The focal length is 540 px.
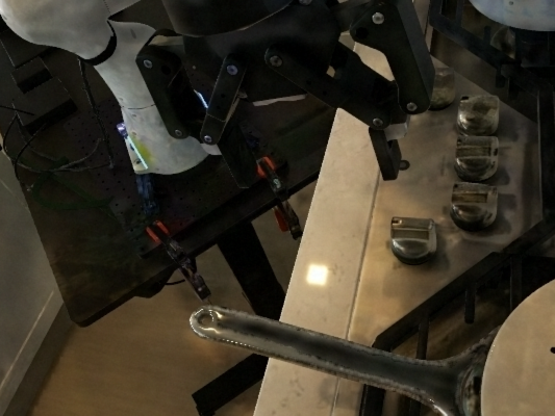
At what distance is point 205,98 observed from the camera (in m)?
1.099

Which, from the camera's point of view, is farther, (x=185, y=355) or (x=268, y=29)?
(x=185, y=355)

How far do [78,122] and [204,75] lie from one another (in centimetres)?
29.2

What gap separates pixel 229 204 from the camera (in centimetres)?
92.1

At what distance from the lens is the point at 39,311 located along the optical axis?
61.47 inches

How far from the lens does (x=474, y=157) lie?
572mm

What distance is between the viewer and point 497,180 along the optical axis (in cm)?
58.4

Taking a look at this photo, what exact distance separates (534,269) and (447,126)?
0.724 feet

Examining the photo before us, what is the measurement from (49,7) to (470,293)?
60.2cm

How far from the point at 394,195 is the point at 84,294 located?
1.797ft

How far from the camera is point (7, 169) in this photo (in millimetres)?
1405

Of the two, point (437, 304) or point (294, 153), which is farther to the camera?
point (294, 153)

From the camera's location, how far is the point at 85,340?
170.1cm

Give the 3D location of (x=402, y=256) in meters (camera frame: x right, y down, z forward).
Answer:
(0.122, 0.048, 0.533)

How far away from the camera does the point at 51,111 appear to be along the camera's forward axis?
116.9cm

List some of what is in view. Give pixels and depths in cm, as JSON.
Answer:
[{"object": "hob knob", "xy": [465, 203], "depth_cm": 53.7}, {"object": "hob grate", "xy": [488, 267], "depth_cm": 47.9}]

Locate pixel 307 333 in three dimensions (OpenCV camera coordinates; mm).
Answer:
(19, 81, 348)

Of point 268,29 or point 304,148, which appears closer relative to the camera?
point 268,29
